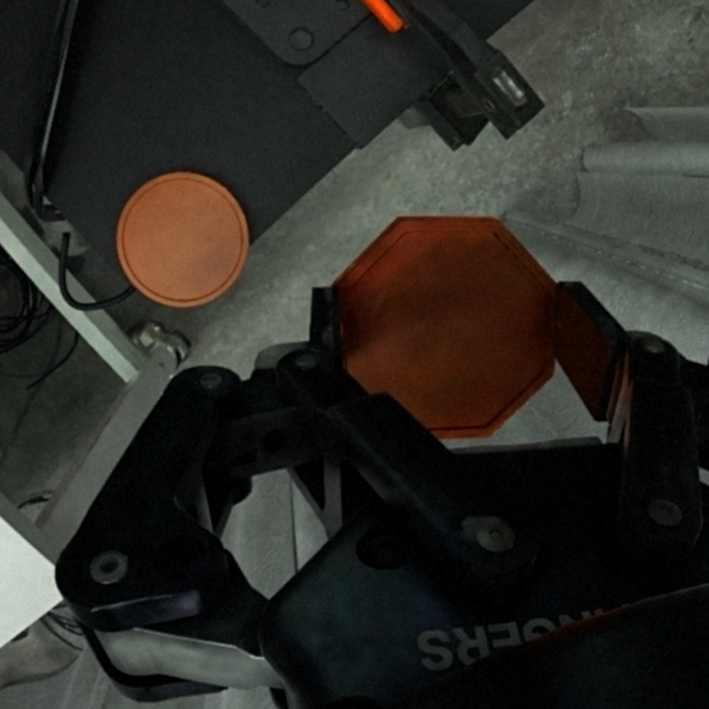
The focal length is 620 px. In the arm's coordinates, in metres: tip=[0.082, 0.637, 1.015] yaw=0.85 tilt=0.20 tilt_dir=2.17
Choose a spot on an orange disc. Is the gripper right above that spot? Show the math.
Orange disc: pixel (159, 230)
Going straight down, the gripper lands at: (317, 178)
Error right in the picture ≈ -0.108 m
Error up in the picture ≈ 0.011 m (measured in the arm's xy plane; from this camera angle, the point appears below the landing spot)
Picture right, in the arm's axes = (cos(yaw), sin(yaw)) = (cos(0.85), sin(0.85)) = (0.660, 0.751)
Picture up, in the arm's axes = (-sin(yaw), cos(yaw)) = (-0.751, 0.660)
Move = error right × picture right + error up × picture up = -0.108 × (0.660, 0.751) + 0.011 × (-0.751, 0.660) = (-0.080, -0.074) m
Target = tip + move = (0.082, 0.637) + (-0.080, -0.074) = (0.002, 0.563) m
Distance to move = √((-0.080)² + (-0.074)²) = 0.109 m
Lined up (within 0.02 m)? 0.109 ≥ 0.02, so no
